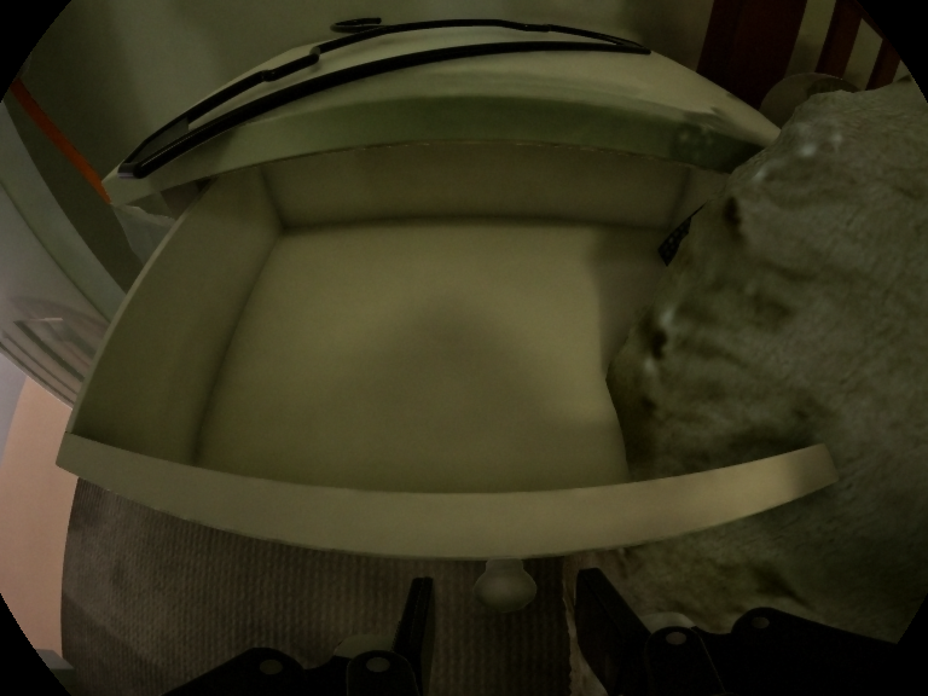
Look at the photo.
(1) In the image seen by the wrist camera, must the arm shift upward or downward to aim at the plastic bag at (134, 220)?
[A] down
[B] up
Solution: B
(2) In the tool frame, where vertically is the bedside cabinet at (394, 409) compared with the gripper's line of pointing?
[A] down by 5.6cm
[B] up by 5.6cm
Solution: B
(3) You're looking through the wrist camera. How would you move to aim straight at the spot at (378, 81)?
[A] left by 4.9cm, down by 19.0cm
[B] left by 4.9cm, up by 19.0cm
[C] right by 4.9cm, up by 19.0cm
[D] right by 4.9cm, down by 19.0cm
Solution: B
